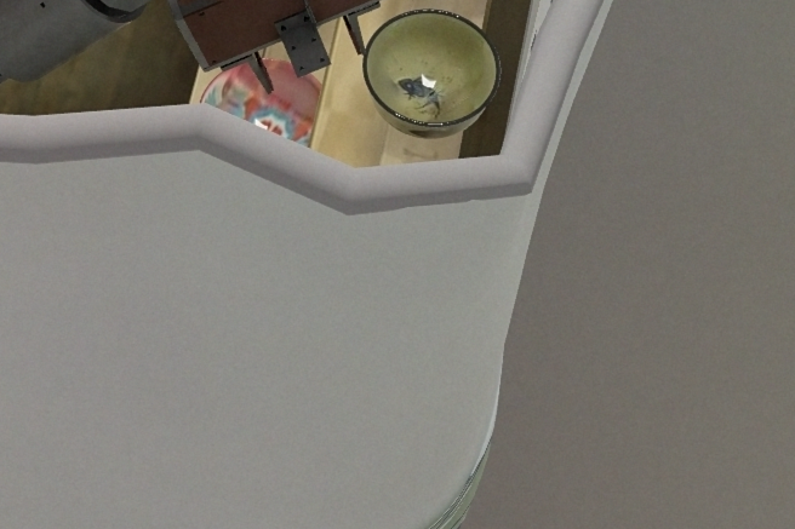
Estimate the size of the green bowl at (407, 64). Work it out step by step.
True span: about 11.5 cm
Edge pixels: (369, 93), (496, 51)
Span in the image = sqrt((496 - 369)^2 + (93 - 51)^2) = 134 px
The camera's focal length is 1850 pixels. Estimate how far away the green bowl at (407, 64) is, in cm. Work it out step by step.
Distance = focal length * true span / span in the image = 1850 * 11.5 / 134 = 158.8 cm
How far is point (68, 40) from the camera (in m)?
1.23
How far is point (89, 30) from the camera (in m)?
1.22
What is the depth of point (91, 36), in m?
1.23
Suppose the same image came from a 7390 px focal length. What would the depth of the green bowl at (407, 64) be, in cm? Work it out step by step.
Distance = focal length * true span / span in the image = 7390 * 11.5 / 134 = 634.2 cm
